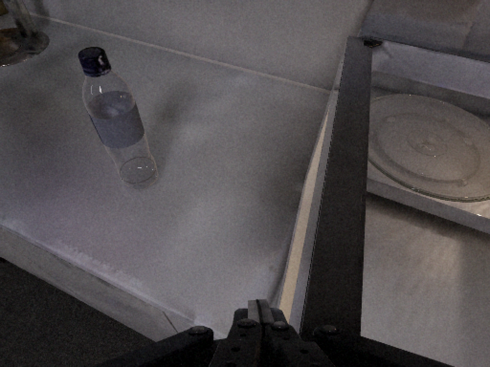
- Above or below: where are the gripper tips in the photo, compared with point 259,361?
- The gripper tips appear above point 259,361 in the photo.
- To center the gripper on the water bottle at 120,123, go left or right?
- Left, judging by the image.
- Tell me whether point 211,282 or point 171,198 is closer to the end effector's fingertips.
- Point 211,282 is the nearer one.
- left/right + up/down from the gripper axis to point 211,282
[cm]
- You'd move 5.3 centimeters left and 3.6 centimeters down.
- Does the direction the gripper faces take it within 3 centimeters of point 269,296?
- No
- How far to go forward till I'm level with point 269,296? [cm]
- Point 269,296: 23.4 centimeters.
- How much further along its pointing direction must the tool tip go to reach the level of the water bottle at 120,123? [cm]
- The water bottle at 120,123: 20.0 centimeters.
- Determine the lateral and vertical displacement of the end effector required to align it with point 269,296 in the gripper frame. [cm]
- It's 2.5 centimeters right and 5.2 centimeters down in the gripper's frame.
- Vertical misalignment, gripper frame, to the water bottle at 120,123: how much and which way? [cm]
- Looks like 17.5 centimeters up.
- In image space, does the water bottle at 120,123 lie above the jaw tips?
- Yes.
